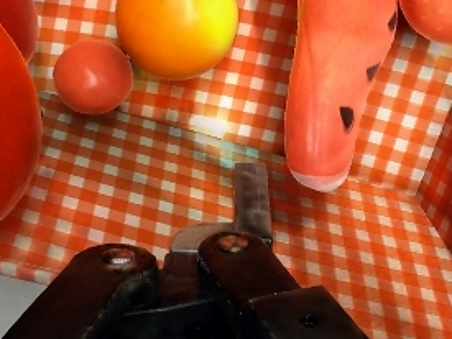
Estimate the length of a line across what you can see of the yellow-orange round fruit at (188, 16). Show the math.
Physical span ≈ 4.5 cm
Edge pixels: (115, 16), (238, 16)
Span in the image = 238 - 115 = 123 px
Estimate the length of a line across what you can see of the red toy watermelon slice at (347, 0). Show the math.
Physical span ≈ 3.3 cm
Edge pixels: (297, 0), (396, 0)
Span in the image = 396 - 297 = 99 px
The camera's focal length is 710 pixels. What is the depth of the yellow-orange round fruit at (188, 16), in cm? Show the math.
Depth = focal length * physical span / span in the image = 710 * 4.5 / 123 = 26.0 cm
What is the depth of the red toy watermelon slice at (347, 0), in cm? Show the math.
Depth = focal length * physical span / span in the image = 710 * 3.3 / 99 = 23.7 cm
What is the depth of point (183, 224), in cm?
24.9
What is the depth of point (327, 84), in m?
0.238
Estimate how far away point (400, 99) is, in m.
0.286
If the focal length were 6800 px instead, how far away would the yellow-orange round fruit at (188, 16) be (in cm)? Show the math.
Depth = focal length * physical span / span in the image = 6800 * 4.5 / 123 = 248.8 cm
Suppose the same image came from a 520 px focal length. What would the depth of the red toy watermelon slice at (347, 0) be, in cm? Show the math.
Depth = focal length * physical span / span in the image = 520 * 3.3 / 99 = 17.3 cm
